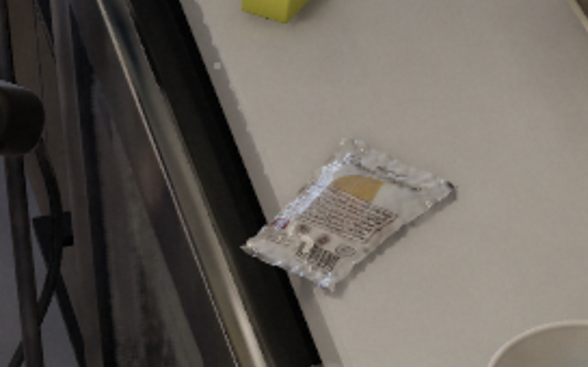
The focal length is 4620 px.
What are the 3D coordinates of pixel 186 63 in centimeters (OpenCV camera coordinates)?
(-6.1, -6.9, 264.9)

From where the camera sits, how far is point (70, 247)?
3539 millimetres

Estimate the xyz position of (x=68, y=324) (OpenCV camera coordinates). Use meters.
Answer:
(-0.164, 0.103, 3.351)

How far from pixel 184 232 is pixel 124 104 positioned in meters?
0.167

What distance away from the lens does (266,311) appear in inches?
97.10

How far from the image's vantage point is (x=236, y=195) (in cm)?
254.9

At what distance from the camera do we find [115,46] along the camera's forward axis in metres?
2.656

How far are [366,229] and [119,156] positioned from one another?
38.9cm

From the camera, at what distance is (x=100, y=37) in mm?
2717

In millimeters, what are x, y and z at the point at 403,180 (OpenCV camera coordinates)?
(58, -2, 2446)

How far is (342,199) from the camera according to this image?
7.963 feet

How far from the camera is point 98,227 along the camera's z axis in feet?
9.643

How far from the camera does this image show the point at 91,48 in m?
2.765

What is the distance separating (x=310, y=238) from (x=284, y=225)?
19mm

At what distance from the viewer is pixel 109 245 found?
290.2 centimetres
